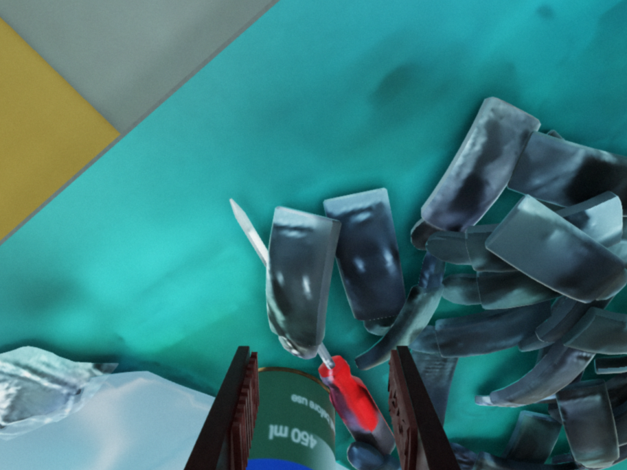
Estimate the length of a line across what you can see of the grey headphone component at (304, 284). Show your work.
Real size ≈ 3.0 cm
Endpoints: (265, 278), (329, 288)
Size in the image = sqrt((329 - 265)^2 + (288 - 278)^2) = 65 px
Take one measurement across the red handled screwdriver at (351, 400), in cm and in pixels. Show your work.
Real size ≈ 2.0 cm
Endpoints: (335, 410), (368, 391)
Size in the image = sqrt((368 - 335)^2 + (410 - 391)^2) = 38 px
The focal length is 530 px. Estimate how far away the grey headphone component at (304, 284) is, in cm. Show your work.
Distance = focal length * real size / size in the image = 530 * 3.0 / 65 = 24.5 cm
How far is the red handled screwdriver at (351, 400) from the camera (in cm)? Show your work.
Distance = focal length * real size / size in the image = 530 * 2.0 / 38 = 27.9 cm
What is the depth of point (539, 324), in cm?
26.3
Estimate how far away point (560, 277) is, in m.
0.207
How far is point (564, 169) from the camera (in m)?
0.206
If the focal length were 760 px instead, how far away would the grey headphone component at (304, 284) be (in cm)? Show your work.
Distance = focal length * real size / size in the image = 760 * 3.0 / 65 = 35.1 cm
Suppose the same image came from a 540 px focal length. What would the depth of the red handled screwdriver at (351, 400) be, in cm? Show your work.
Distance = focal length * real size / size in the image = 540 * 2.0 / 38 = 28.4 cm
